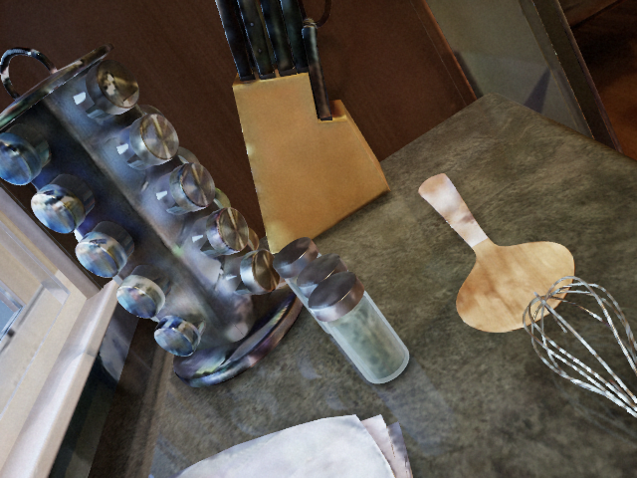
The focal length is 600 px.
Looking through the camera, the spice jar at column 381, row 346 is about 47.0 cm away.
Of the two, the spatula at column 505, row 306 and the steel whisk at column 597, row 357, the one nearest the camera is the steel whisk.
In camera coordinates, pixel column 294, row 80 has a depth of 69.7 cm.
